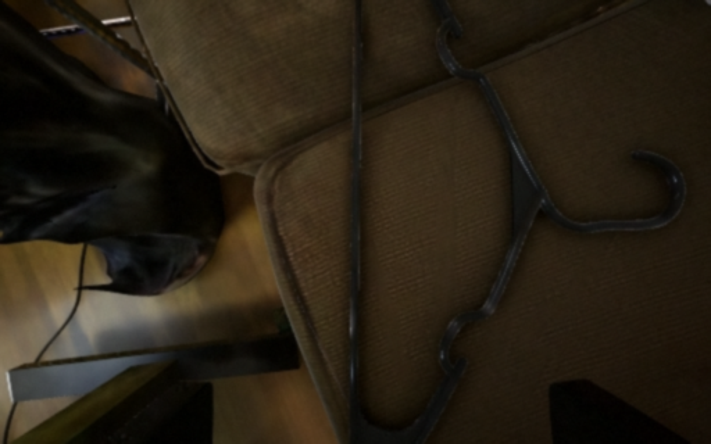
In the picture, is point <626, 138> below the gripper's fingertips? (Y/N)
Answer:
N
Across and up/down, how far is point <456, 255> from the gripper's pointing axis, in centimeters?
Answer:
6.8 cm right and 2.6 cm up
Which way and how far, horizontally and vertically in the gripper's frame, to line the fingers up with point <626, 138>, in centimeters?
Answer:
19.6 cm right and 11.3 cm up
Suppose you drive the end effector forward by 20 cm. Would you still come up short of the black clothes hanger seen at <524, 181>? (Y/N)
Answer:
N
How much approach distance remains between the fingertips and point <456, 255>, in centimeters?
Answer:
13.2 cm
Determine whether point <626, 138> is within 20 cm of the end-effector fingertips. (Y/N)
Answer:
N
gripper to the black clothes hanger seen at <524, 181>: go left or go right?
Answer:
right
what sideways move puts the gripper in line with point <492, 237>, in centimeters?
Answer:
9.4 cm right
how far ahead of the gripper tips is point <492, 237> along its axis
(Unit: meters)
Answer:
0.131 m
